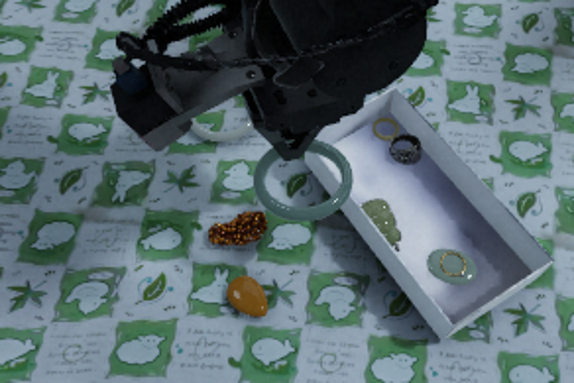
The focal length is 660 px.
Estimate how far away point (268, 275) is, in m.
0.541
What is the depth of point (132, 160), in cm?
59.7
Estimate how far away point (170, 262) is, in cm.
55.1
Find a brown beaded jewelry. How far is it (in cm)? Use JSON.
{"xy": [250, 220], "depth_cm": 54.8}
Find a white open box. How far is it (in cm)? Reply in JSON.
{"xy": [486, 226], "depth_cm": 54.3}
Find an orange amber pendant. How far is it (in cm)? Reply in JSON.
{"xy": [250, 299], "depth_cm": 52.0}
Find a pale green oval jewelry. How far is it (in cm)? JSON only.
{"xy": [451, 262], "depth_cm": 52.5}
